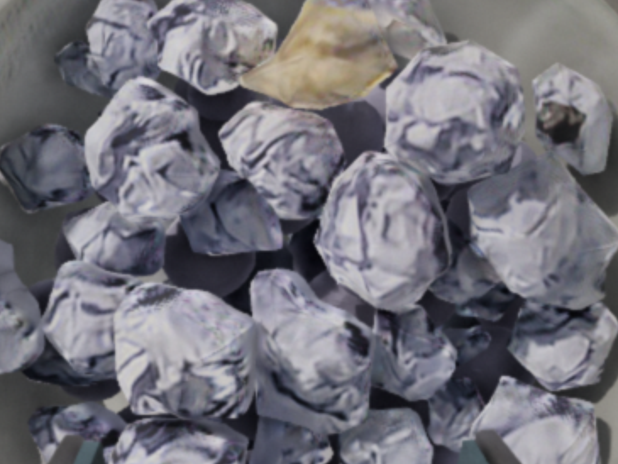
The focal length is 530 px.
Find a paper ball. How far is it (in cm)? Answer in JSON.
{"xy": [165, 371], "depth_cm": 13.7}
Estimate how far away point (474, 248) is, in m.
0.17
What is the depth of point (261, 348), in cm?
15.8
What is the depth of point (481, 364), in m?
0.19
